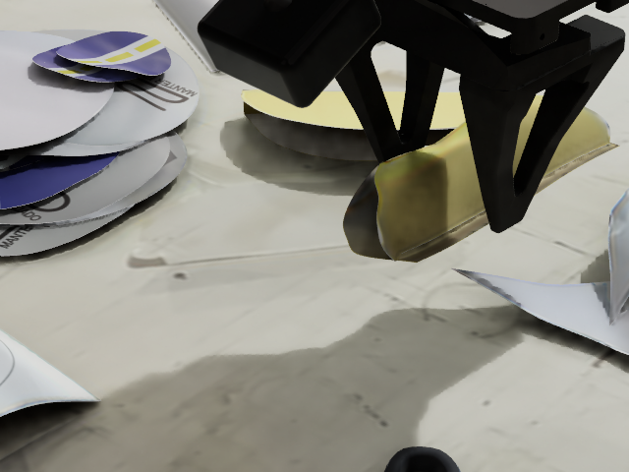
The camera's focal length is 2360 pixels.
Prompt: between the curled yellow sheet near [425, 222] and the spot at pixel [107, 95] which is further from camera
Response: The spot at pixel [107, 95]

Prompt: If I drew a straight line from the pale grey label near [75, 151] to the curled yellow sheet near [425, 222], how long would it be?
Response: Roughly 21.0 cm

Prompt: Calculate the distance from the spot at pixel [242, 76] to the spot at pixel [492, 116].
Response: Roughly 8.8 cm

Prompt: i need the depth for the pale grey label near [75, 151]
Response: Roughly 97.6 cm

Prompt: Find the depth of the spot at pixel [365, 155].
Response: Roughly 99.8 cm

